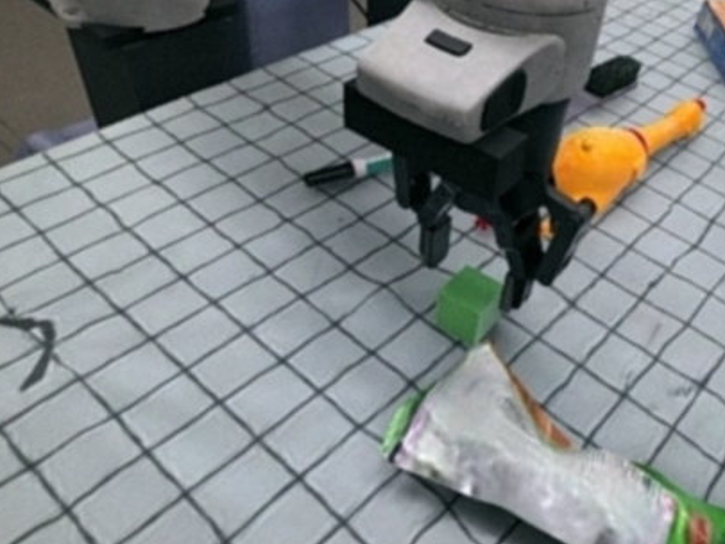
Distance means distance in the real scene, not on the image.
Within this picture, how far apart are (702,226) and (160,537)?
495mm

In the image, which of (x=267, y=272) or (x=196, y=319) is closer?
(x=196, y=319)

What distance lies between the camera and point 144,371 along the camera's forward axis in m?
0.466

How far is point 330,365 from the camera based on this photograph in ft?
1.523

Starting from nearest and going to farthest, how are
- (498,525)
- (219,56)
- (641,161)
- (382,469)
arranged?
(498,525) < (382,469) < (641,161) < (219,56)

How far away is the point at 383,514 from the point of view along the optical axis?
0.388m

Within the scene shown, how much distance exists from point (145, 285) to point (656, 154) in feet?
1.638

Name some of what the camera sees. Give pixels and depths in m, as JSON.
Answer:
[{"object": "green cube", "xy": [460, 305], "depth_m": 0.451}, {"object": "snack bag", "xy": [706, 543], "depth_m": 0.332}]

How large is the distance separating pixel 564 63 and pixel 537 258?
140mm

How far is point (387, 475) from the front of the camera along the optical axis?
0.405m

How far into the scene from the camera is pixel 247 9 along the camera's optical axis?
35.33 inches

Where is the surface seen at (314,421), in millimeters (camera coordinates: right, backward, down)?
(-27, -432, 94)

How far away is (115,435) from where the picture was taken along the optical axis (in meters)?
0.433

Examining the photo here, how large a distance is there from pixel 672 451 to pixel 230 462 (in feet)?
0.913

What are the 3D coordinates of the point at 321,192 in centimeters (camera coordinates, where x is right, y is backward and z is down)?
(-3.3, -59.9, -7.2)

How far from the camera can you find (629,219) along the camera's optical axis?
571 millimetres

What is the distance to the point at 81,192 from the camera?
1.958 ft

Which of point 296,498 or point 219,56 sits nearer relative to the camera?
point 296,498
